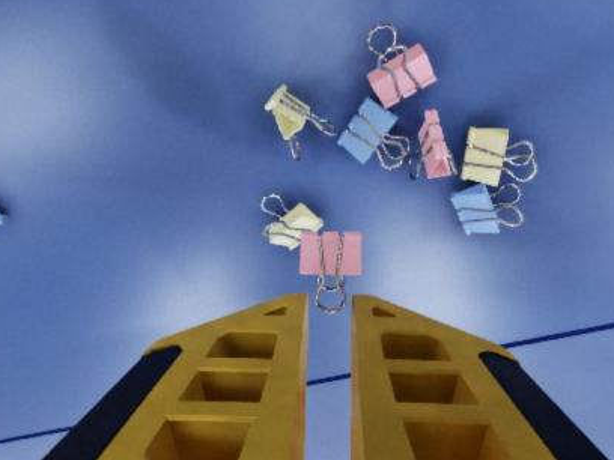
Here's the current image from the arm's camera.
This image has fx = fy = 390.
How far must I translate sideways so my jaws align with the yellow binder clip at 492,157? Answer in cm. Roughly 4.3 centimeters right for the yellow binder clip at 492,157.
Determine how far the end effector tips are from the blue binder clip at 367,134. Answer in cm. Approximately 4.5 centimeters.
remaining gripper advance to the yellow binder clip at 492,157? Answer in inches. Around 1.1 inches forward.
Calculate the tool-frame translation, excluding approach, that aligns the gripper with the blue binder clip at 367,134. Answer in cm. To center the blue binder clip at 367,134 on the tool axis, the gripper moves 0.9 centimeters right and 3.4 centimeters up.
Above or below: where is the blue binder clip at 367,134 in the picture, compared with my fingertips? In the picture, the blue binder clip at 367,134 is above the fingertips.
